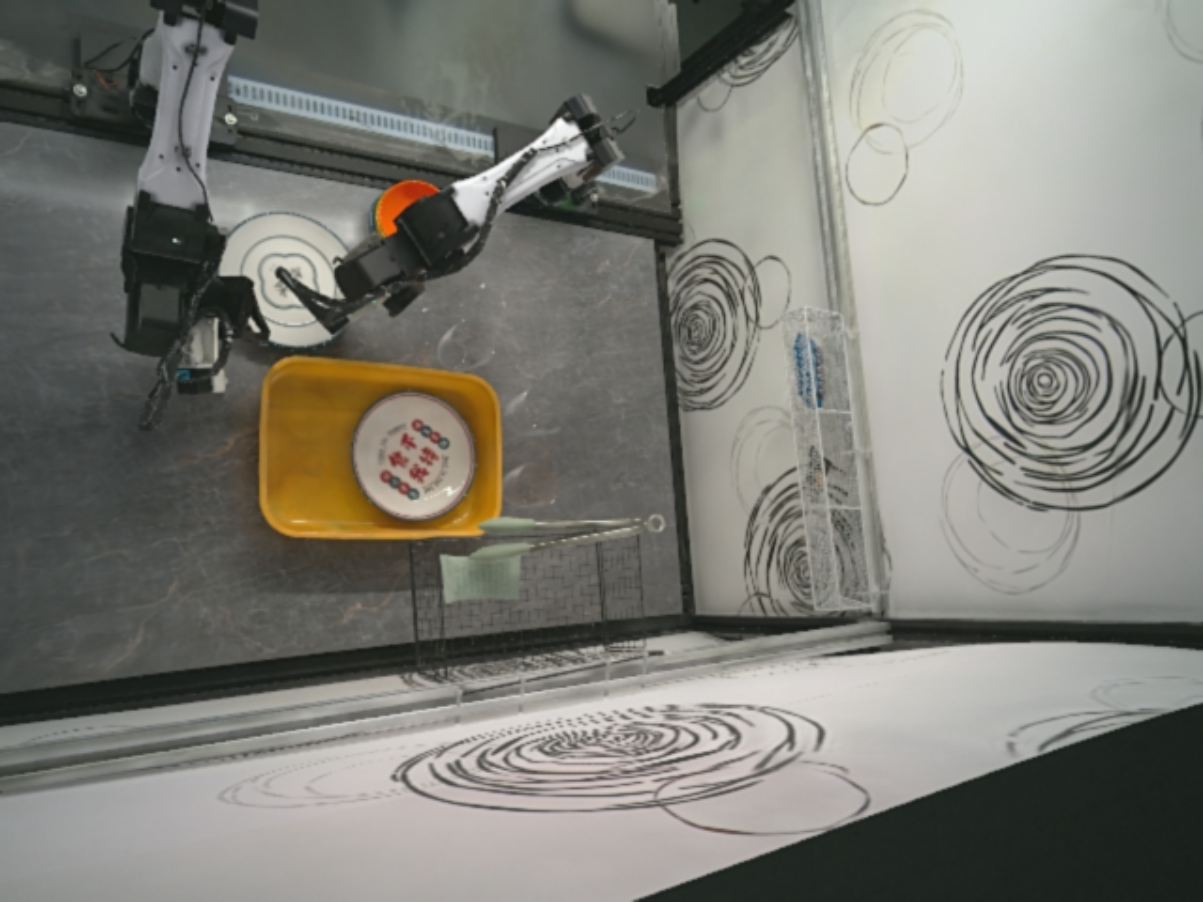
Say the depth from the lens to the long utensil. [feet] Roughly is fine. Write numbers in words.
three feet

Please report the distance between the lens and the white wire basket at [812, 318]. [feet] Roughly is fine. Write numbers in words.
four feet

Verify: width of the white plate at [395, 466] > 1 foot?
no

